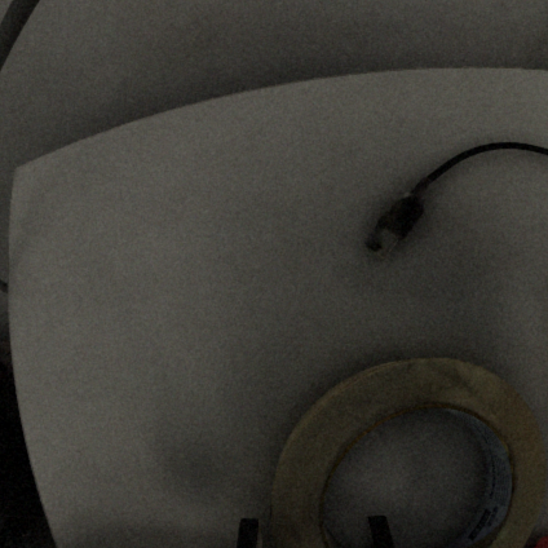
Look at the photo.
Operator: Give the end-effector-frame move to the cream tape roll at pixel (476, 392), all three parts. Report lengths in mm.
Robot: Right by 63 mm, then up by 44 mm, then forward by 24 mm
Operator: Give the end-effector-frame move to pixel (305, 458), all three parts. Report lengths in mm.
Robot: Left by 3 mm, then up by 26 mm, then forward by 15 mm
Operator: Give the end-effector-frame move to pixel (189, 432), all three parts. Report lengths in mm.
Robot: Left by 52 mm, then up by 20 mm, then forward by 37 mm
